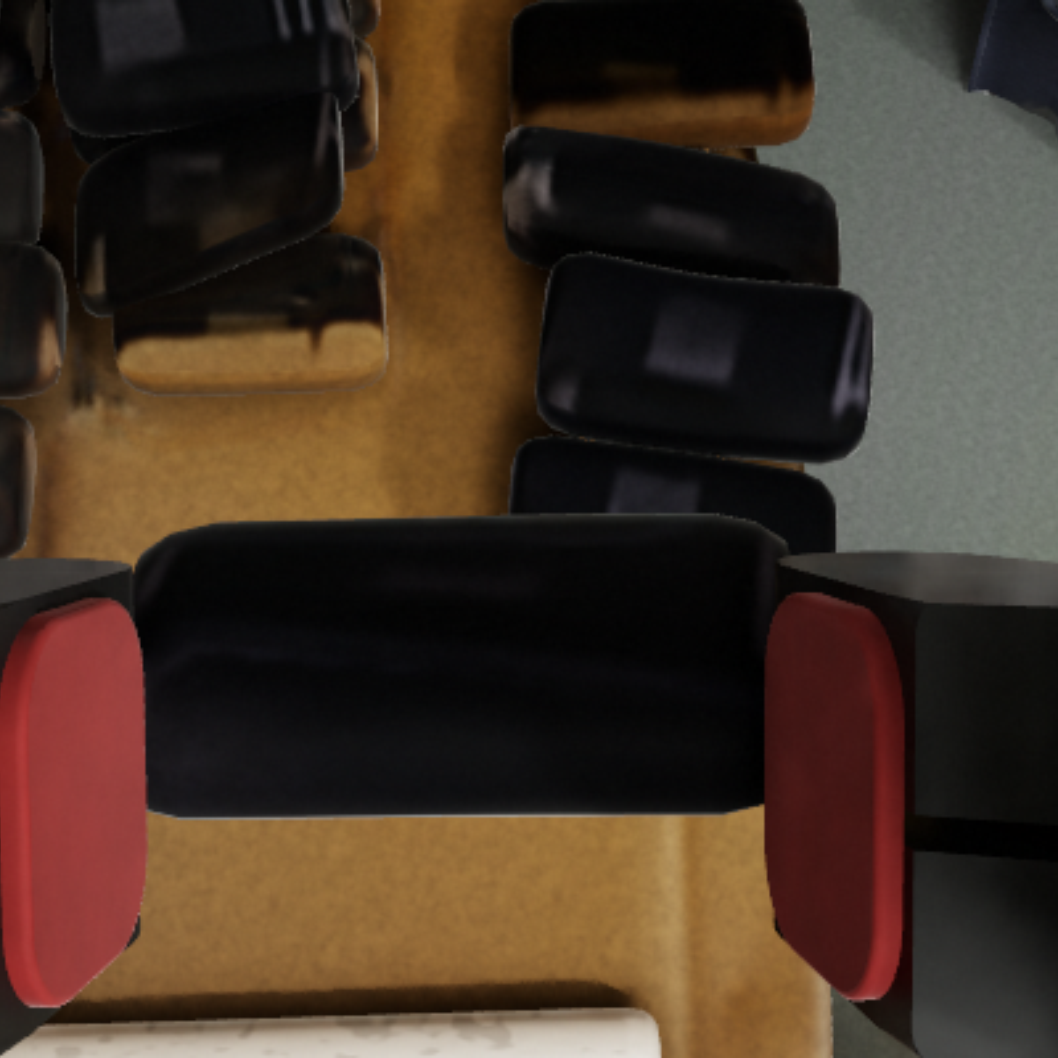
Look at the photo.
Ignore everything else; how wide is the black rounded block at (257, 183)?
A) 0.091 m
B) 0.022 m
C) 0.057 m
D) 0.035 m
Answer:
D) 0.035 m
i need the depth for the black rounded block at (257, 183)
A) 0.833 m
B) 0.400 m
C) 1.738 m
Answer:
B) 0.400 m
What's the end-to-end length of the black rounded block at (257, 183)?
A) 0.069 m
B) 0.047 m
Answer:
A) 0.069 m
